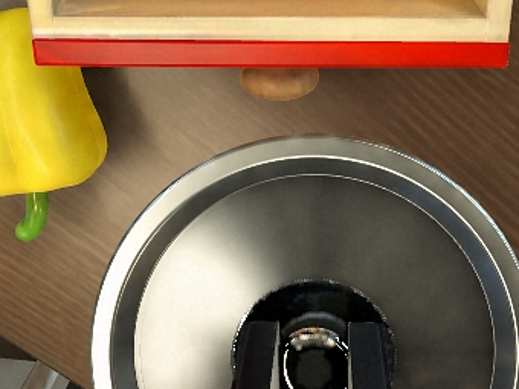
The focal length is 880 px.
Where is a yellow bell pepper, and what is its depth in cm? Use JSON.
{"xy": [40, 125], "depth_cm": 26.5}
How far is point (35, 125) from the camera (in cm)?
26.5
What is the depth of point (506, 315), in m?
0.19
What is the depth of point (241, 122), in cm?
30.8
